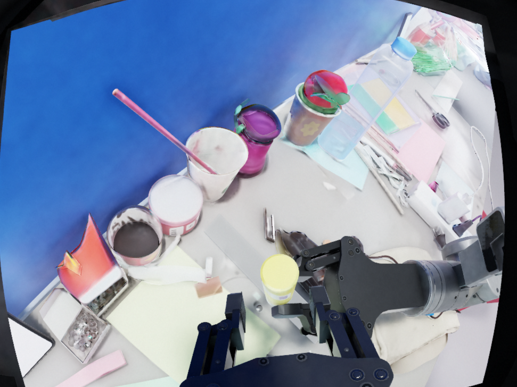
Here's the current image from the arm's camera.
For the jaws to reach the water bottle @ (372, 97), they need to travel 15.9 cm to the right, 10.9 cm up and 29.3 cm forward.
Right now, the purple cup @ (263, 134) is 25.5 cm from the gripper tips.
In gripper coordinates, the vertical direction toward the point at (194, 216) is down.
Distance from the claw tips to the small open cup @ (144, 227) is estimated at 23.8 cm.
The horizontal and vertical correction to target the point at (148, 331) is 13.6 cm to the left and 13.2 cm down.
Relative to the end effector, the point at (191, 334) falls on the left.
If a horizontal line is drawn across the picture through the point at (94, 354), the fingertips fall above it.
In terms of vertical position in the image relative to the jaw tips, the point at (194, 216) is further up.
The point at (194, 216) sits 19.7 cm from the gripper's fingertips.
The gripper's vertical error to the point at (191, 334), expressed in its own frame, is 14.3 cm down.
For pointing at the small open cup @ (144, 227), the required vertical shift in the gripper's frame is down.
